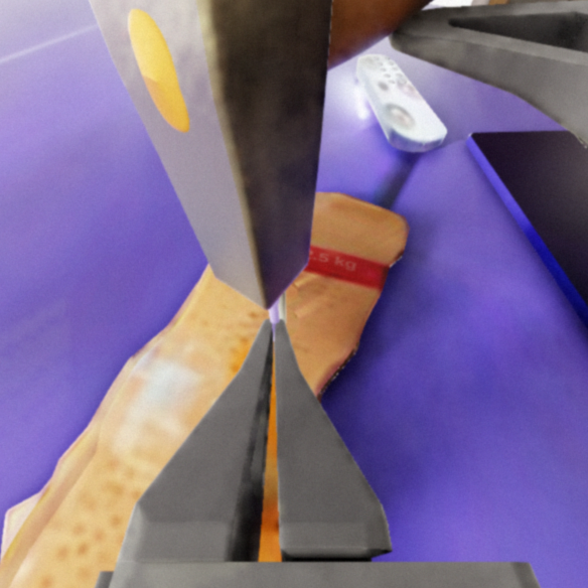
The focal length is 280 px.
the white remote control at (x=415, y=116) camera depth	27.6 centimetres
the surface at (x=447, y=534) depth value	12.8 centimetres
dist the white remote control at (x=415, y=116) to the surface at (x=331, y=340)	25.4 centimetres
